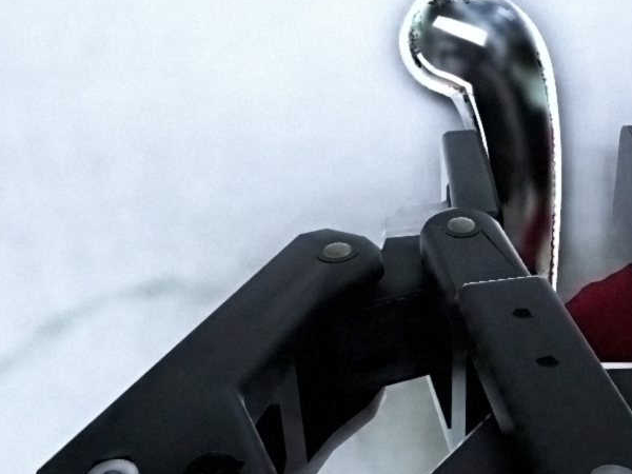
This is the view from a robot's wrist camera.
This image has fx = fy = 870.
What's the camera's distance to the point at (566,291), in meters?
Looks like 0.194 meters.
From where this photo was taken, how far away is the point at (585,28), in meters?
It's roughly 0.176 meters from the lens.
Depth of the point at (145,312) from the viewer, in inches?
About 8.1 inches from the camera.
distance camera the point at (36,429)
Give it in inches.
The point at (36,429) sits about 8.6 inches away.
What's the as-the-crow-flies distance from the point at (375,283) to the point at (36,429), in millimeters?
It comes to 130 millimeters.
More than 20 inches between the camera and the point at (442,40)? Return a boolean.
false
